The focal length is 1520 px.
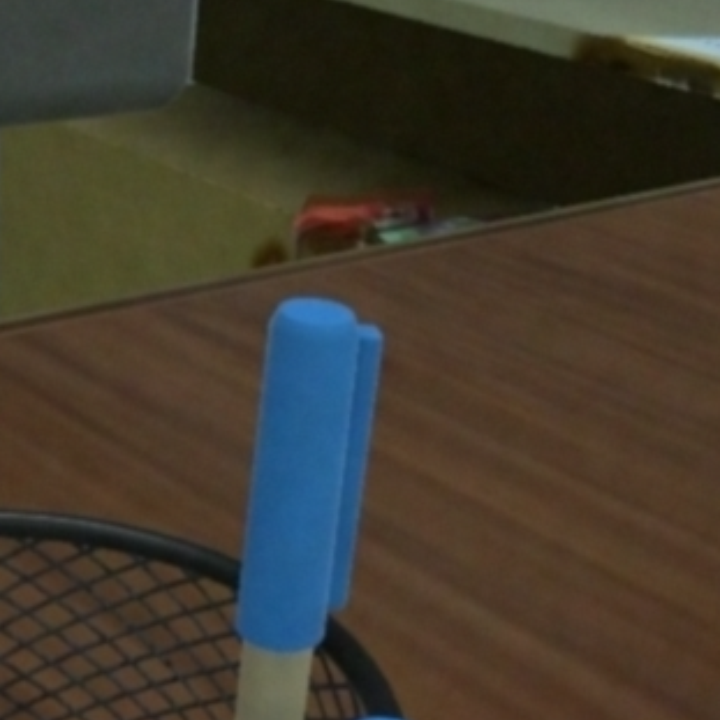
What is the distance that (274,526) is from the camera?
0.509 ft

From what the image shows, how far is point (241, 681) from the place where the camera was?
0.542 feet

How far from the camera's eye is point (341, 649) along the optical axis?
179 mm

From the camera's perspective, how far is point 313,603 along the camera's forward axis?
0.523ft

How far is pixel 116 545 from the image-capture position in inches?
7.83

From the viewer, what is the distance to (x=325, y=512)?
0.511 ft

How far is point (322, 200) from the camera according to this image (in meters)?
1.534
